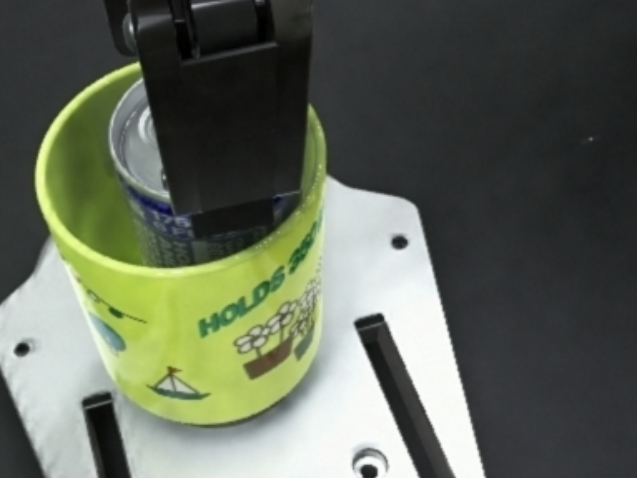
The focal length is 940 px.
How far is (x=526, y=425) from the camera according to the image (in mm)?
370

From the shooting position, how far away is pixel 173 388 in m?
0.303

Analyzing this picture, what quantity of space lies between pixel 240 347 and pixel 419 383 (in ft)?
0.318

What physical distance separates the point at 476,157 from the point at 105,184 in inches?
7.78

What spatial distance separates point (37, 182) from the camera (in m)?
0.268

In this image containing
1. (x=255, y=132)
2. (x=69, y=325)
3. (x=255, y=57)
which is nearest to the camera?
(x=255, y=57)

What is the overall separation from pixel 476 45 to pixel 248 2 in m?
0.369

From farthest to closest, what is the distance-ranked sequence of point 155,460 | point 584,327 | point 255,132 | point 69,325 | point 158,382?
point 584,327 → point 69,325 → point 155,460 → point 158,382 → point 255,132

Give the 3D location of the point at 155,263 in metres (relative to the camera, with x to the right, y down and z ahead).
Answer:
(-0.048, 0.007, 0.273)

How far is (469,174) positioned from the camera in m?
0.446

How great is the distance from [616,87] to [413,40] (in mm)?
100

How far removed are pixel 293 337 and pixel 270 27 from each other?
170 millimetres

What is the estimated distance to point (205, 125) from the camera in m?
0.160

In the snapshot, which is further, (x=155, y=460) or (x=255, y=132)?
(x=155, y=460)

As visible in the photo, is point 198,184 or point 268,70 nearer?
point 268,70

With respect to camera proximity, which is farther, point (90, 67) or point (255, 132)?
point (90, 67)

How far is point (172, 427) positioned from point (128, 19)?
229mm

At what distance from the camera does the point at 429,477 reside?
357 millimetres

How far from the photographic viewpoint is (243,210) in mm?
236

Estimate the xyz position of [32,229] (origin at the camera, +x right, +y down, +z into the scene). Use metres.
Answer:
(-0.134, -0.005, 0.429)

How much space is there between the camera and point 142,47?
140mm

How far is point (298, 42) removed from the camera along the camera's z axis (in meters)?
0.146

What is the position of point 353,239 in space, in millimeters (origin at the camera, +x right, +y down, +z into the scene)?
(14, 0, 399)
